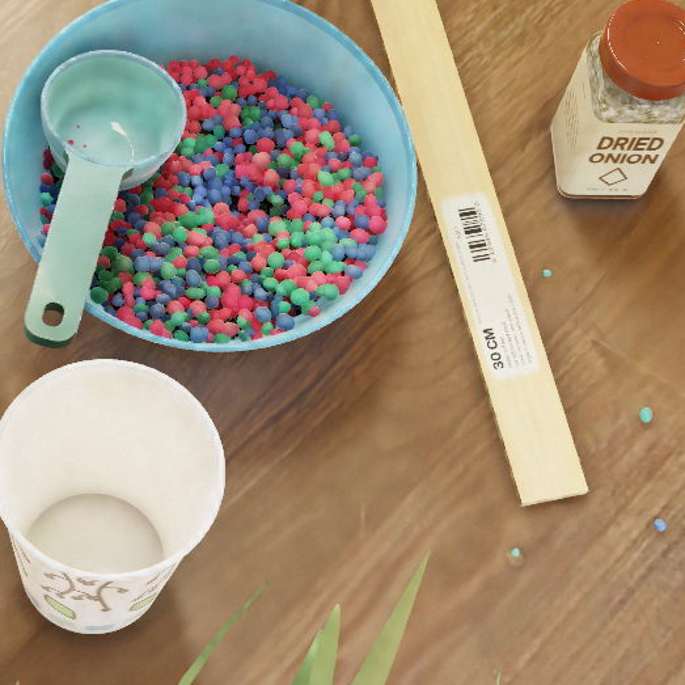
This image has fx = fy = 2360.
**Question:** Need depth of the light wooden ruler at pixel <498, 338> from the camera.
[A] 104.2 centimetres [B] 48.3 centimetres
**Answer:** A

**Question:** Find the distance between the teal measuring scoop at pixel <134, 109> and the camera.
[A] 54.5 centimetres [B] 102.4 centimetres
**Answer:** B

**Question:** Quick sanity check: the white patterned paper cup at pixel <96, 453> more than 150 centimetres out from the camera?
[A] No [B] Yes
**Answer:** A

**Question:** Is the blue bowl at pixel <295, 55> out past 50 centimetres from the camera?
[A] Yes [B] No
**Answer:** A

